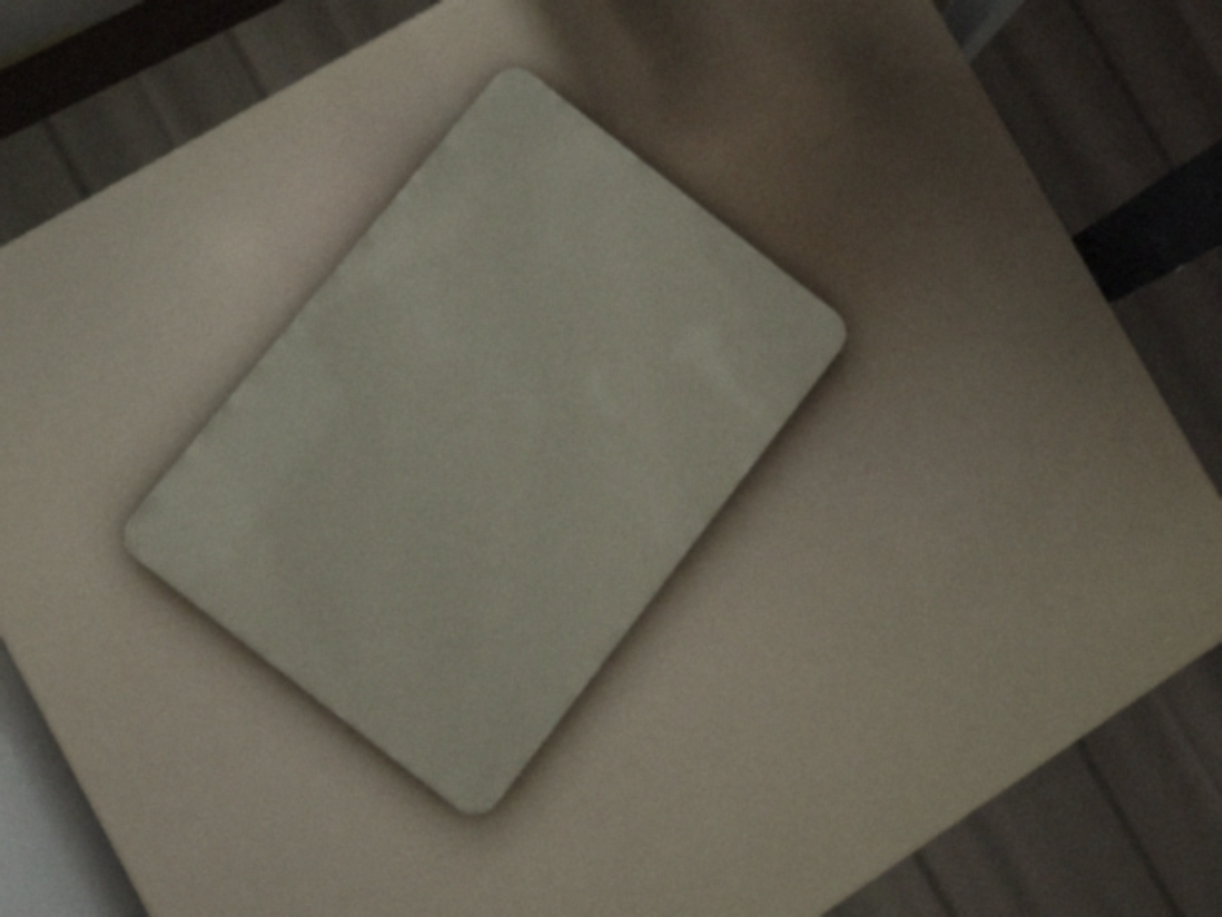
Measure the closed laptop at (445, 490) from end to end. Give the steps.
Actual span ≈ 31.9 cm
Endpoints: (296, 683), (679, 189)
Apparent span = √((679 − 296)² + (683 − 189)²) = 625 px
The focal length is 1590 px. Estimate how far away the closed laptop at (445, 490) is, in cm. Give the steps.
Depth = focal length × actual span / apparent span = 1590 × 31.9 / 625 = 81.2 cm
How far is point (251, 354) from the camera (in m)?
0.818
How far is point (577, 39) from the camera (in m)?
0.855
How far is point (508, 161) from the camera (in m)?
0.823
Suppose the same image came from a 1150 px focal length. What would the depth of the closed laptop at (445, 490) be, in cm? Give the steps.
Depth = focal length × actual span / apparent span = 1150 × 31.9 / 625 = 58.7 cm
